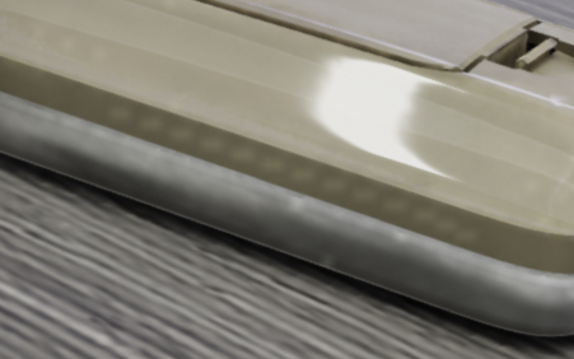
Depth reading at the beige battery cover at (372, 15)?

about 9.3 inches

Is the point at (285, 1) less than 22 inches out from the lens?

yes

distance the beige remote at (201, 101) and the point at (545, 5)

about 3.9 inches

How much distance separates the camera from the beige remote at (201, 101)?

about 9.1 inches

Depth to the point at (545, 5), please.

about 12.5 inches

